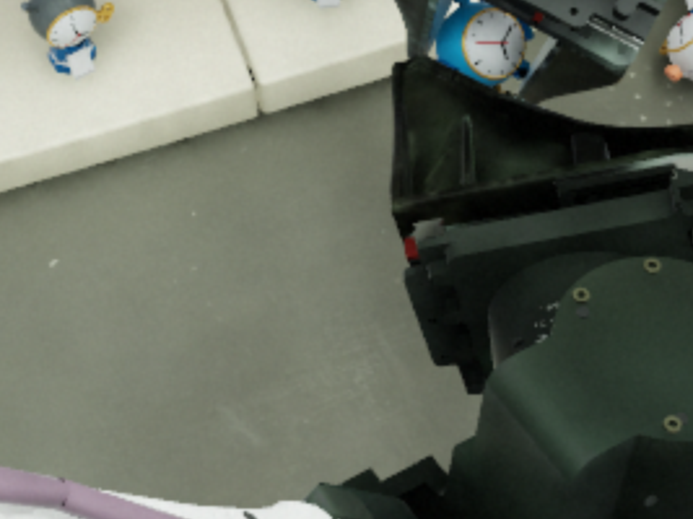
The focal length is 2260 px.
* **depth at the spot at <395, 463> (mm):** 898
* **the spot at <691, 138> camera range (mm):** 686
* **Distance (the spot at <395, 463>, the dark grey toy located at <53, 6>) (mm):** 239
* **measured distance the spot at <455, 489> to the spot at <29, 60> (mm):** 431
